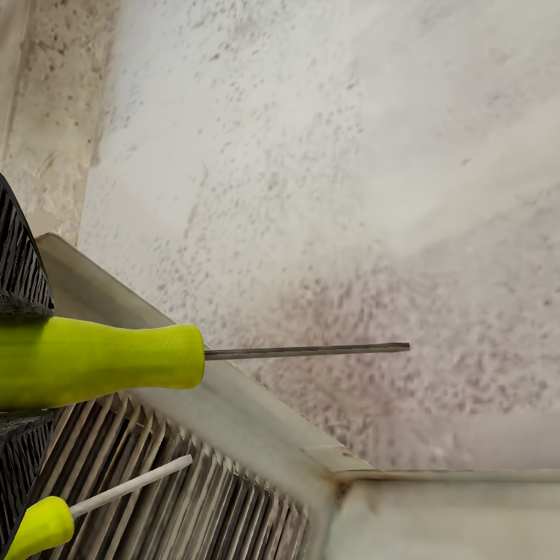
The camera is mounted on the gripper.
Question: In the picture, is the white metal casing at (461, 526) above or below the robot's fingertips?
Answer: below

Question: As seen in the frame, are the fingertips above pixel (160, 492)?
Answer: yes

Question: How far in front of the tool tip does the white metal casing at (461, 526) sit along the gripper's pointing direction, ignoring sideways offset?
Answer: 10 inches

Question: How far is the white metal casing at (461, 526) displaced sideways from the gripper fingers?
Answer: right: 5 inches

